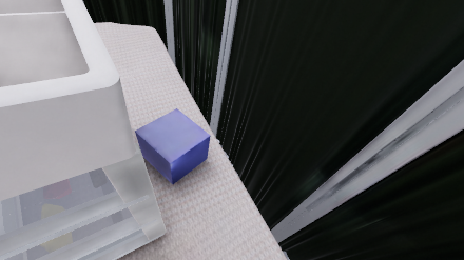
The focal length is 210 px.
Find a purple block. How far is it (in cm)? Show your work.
Position in the image: (182, 145)
Endpoints: (156, 119), (194, 168)
Size in pixels = sqrt((194 - 156)^2 + (168 - 119)^2) = 62 px
Physical size ≈ 9.1 cm
Depth = focal length * physical size / size in pixels = 210 * 9.1 / 62 = 30.8 cm
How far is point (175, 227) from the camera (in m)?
0.28
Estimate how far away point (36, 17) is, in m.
0.10
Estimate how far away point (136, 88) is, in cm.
41.5
